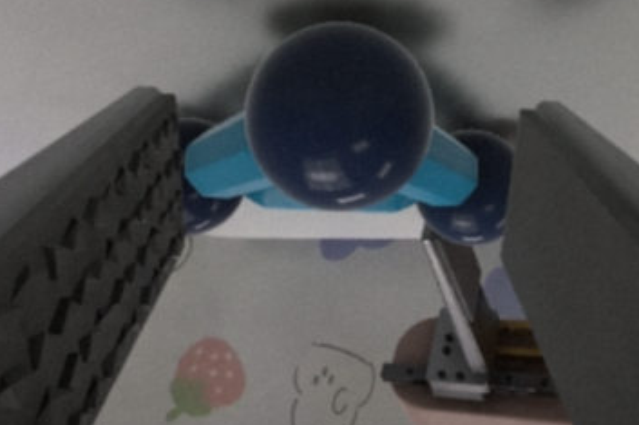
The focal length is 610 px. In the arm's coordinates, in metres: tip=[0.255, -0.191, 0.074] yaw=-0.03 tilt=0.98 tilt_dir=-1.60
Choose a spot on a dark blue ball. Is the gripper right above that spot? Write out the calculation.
Dark blue ball: pixel (330, 120)
Where the gripper would land: (349, 97)
Offset right in the image ≈ -0.003 m
Offset up in the image ≈ -0.001 m
Image right, in the arm's axes = (cos(yaw), sin(yaw)) = (cos(-0.03), sin(-0.03)) = (1.000, -0.030)
Image up, in the arm's axes = (-sin(yaw), cos(yaw)) = (0.030, 1.000)
Move = offset right × image right + offset up × image up = -0.003 × (1.000, -0.030) + (-0.001) × (0.030, 1.000) = (-0.003, -0.001) m
Goal = tip + move = (0.255, -0.191) + (-0.003, -0.001) = (0.252, -0.192) m
Length of the move = √((-0.003)² + (-0.001)²) = 0.003 m
Lined up (within 0.02 m)? 0.003 < 0.02, so yes
